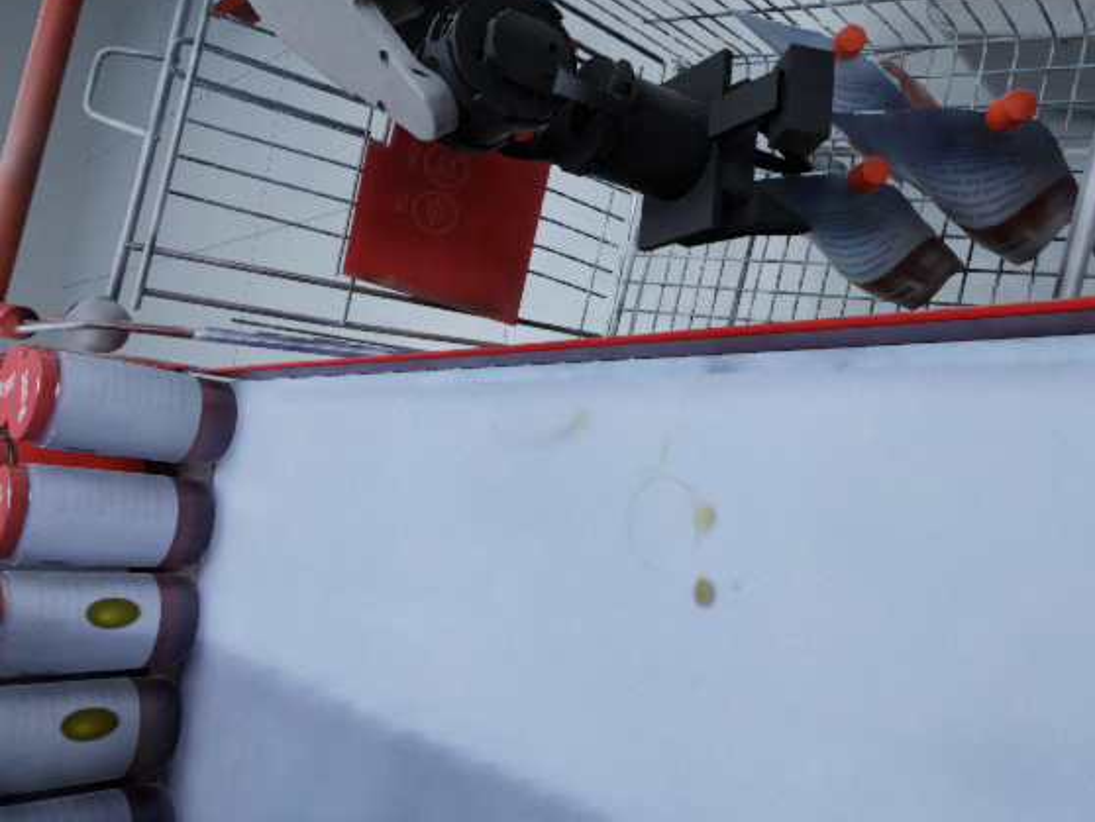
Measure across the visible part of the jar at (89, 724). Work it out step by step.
Physical size ≈ 5.5 cm
Edges: (86, 680), (93, 782)
Size in pixels = √((93 − 86)² + (782 − 680)²) = 102 px
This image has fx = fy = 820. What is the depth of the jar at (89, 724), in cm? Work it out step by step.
Depth = focal length × physical size / size in pixels = 820 × 5.5 / 102 = 44.2 cm
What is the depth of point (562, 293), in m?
1.583
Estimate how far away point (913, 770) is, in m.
0.222
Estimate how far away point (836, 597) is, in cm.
24.5
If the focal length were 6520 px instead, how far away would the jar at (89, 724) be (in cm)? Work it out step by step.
Depth = focal length × physical size / size in pixels = 6520 × 5.5 / 102 = 351.6 cm
